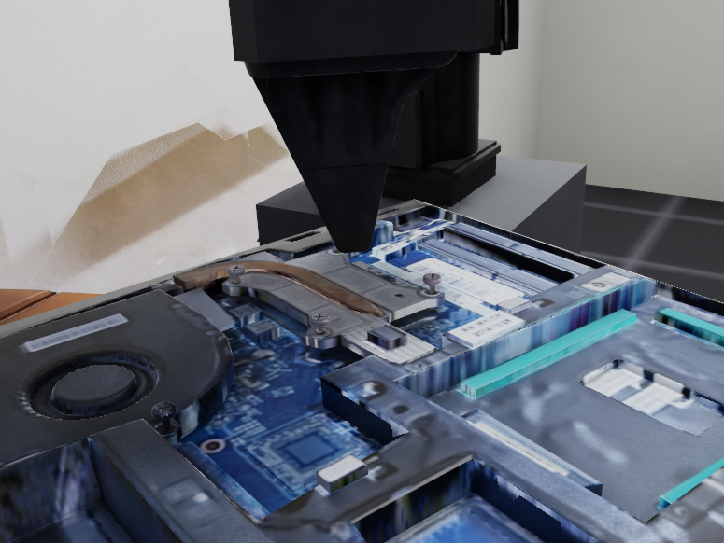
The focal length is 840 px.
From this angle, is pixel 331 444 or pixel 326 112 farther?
pixel 326 112

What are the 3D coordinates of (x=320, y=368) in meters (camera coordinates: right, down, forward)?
(-0.012, 0.029, 0.249)

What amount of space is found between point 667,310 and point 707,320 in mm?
13

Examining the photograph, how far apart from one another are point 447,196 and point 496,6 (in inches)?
3.81

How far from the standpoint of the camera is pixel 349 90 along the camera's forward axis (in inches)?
9.92

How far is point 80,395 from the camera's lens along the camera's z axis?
0.225 m

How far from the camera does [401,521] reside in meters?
0.180

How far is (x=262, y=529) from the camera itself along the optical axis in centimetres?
17.0

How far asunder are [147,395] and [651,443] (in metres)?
0.133

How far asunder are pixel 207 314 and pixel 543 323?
0.107 metres

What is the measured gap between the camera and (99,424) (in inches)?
8.34

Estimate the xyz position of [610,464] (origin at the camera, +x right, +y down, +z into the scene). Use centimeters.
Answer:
(6.0, 4.6, 20.2)

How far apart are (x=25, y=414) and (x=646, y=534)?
0.504 feet

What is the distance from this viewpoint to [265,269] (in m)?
0.299

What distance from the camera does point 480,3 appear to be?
192 mm

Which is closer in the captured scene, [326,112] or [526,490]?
[526,490]

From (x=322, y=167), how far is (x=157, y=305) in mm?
72

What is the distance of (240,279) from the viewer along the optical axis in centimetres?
29.3

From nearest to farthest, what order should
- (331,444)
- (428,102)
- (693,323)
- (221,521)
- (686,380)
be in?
1. (221,521)
2. (331,444)
3. (686,380)
4. (693,323)
5. (428,102)

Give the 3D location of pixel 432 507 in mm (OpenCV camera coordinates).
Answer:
(16, 52, 186)

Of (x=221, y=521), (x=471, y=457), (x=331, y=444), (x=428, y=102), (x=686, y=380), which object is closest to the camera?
(x=221, y=521)

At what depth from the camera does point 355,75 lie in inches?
9.84

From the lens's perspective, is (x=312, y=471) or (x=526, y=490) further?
(x=312, y=471)
